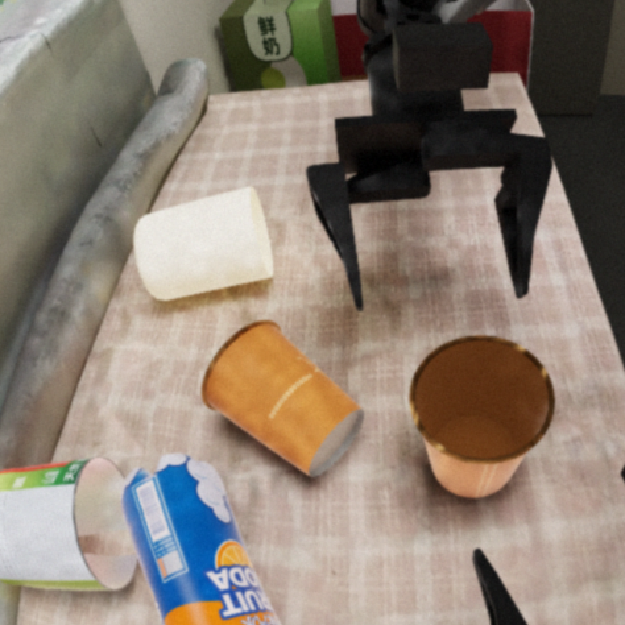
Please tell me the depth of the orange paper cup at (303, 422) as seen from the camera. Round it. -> 0.32 metres
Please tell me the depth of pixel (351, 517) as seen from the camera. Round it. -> 0.33 metres
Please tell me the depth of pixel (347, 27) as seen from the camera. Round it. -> 1.02 metres
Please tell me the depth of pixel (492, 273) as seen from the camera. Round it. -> 0.43 metres
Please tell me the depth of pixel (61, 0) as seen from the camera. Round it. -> 0.48 metres
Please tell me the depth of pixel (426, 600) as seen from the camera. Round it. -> 0.29 metres
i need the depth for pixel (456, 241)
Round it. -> 0.45 metres
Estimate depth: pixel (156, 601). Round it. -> 0.27 metres
